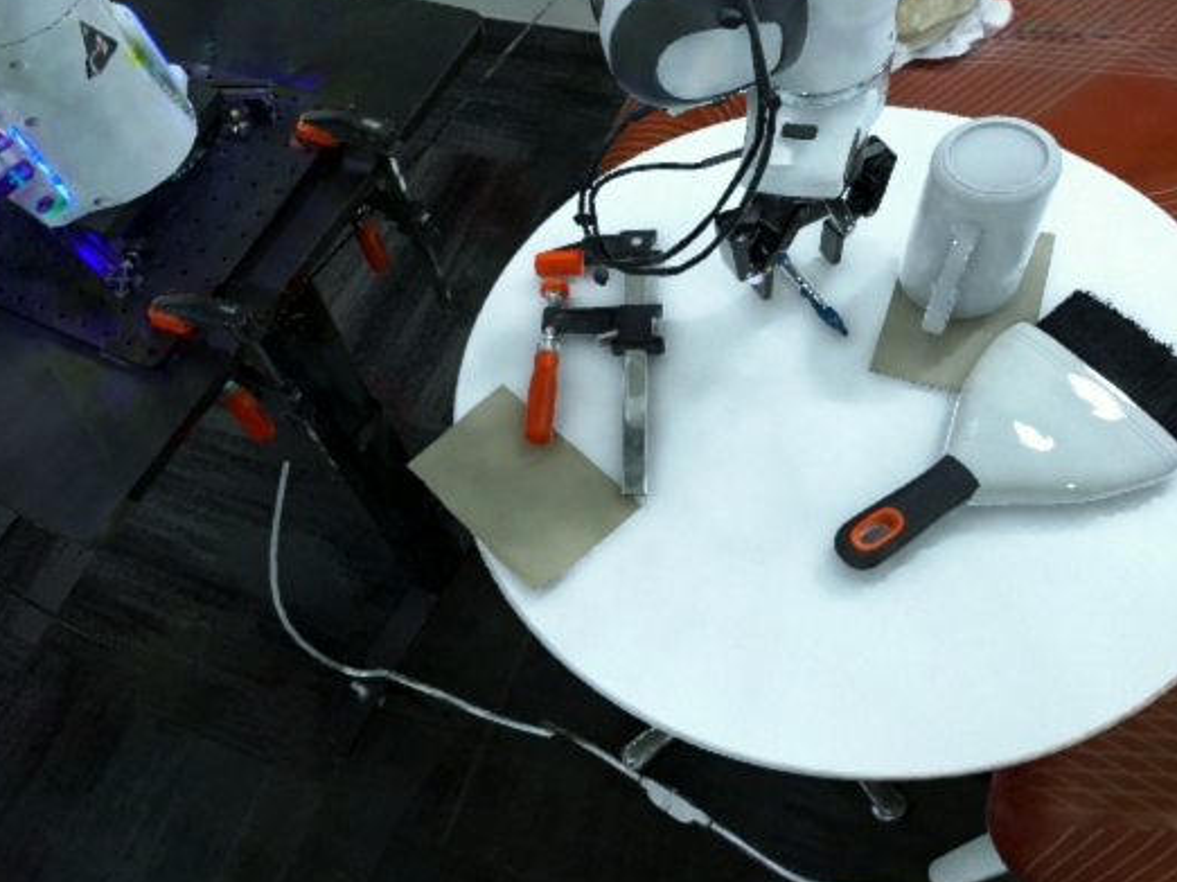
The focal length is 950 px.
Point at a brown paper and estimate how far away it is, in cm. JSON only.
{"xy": [537, 519], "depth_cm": 73.7}
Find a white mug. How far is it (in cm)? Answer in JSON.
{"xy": [997, 208], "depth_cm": 64.6}
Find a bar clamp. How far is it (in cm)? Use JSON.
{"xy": [639, 334], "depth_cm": 77.8}
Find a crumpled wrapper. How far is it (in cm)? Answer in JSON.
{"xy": [950, 41], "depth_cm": 121.9}
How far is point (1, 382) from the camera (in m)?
0.782
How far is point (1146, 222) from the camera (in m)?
0.755
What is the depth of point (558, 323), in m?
0.571
